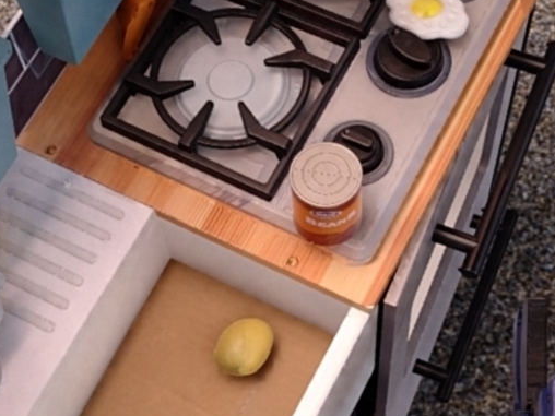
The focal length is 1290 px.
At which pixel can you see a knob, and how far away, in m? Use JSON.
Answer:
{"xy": [413, 64], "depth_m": 0.878}

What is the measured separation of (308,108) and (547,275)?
0.602 m

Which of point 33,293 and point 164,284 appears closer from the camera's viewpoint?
point 33,293

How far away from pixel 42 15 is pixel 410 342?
0.483 meters

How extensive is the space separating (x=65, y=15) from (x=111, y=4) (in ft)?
0.262

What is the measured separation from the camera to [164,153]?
0.874 metres

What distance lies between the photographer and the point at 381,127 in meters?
0.877

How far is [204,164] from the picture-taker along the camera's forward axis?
860mm

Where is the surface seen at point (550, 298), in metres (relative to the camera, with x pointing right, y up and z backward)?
(0.289, -0.096, -1.395)

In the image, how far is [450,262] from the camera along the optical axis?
1.175 meters

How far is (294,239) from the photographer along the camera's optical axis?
858 mm

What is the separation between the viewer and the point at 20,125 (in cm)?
89.5

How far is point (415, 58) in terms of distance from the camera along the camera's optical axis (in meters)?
0.873

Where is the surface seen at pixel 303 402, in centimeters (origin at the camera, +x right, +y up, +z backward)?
(1.6, -12.3, -82.2)

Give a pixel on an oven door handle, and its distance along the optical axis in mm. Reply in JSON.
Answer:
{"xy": [444, 248], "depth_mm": 1169}

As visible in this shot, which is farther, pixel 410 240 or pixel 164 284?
pixel 164 284

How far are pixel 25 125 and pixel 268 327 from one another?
8.72 inches

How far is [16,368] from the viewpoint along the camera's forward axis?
82.7cm
